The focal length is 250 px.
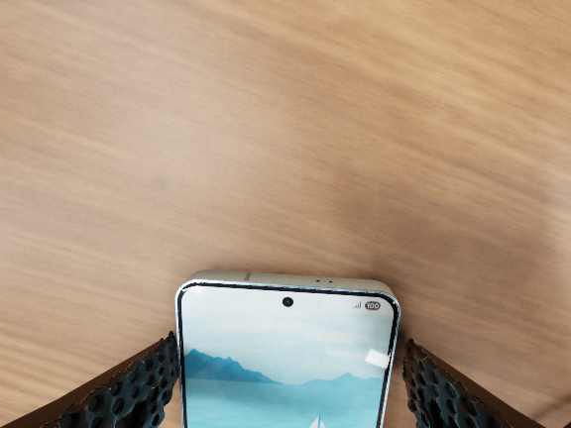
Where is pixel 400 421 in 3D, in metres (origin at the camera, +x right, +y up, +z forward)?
(0.046, -0.082, 0.097)

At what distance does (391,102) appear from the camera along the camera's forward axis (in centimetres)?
7.2

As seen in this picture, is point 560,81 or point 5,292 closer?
point 560,81

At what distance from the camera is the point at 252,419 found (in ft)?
0.29

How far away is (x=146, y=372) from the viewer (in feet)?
0.24

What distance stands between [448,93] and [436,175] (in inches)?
0.93

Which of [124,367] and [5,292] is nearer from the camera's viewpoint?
[124,367]

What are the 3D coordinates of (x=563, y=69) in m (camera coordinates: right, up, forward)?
(0.080, 0.041, 0.068)

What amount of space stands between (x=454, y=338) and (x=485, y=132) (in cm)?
7.2

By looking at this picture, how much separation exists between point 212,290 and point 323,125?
0.197ft

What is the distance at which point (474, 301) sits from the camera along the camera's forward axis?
0.09 metres

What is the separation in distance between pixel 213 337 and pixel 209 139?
62mm

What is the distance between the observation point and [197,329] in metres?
0.08

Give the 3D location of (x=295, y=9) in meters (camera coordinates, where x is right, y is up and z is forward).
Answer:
(0.003, 0.055, 0.068)

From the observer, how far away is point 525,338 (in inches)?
3.42

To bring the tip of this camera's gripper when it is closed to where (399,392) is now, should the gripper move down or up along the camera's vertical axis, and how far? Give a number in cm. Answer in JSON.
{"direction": "down", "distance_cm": 1.8}

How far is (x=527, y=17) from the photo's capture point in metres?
0.07

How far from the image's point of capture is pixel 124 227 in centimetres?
8.4

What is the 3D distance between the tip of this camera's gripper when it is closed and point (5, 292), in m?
0.10

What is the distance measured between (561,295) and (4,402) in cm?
20.7

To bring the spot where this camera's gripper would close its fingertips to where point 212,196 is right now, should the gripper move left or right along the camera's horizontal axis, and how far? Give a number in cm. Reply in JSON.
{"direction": "left", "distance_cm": 2.5}

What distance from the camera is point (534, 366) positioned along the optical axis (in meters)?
0.09

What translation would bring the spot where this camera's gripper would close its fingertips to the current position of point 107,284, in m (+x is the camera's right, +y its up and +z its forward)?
(-0.061, 0.026, 0.001)

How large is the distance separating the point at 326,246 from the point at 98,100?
80 mm
